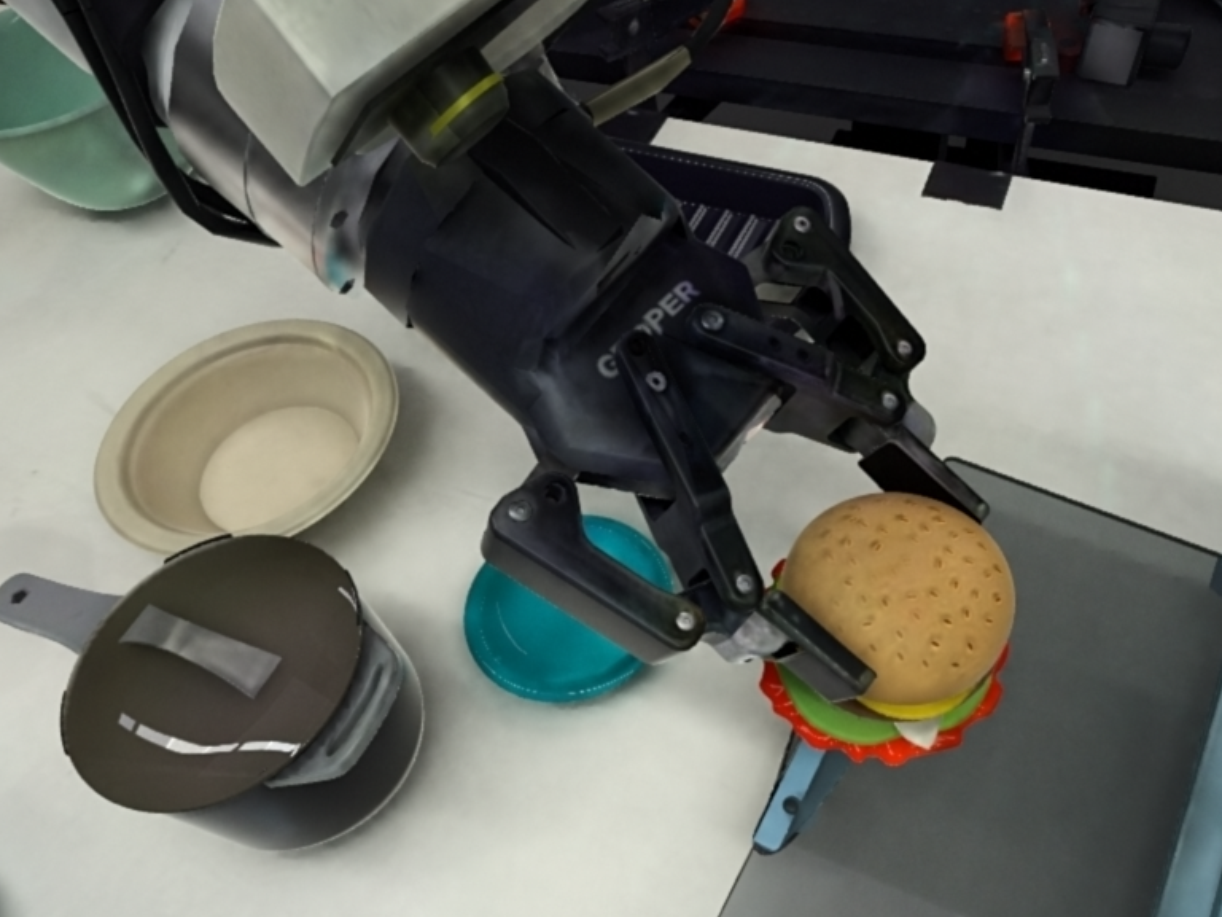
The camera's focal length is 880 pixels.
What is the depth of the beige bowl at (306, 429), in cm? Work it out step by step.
Actual size ~ 15.9 cm
Edges: (95, 459), (397, 408)
Size in the image = sqrt((397 - 95)**2 + (459 - 408)**2) = 306 px
Distance from the camera = focal length * actual size / size in the image = 880 * 15.9 / 306 = 45.7 cm
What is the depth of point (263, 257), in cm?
58.3
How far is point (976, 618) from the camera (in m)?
0.24
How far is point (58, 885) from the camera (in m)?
0.38
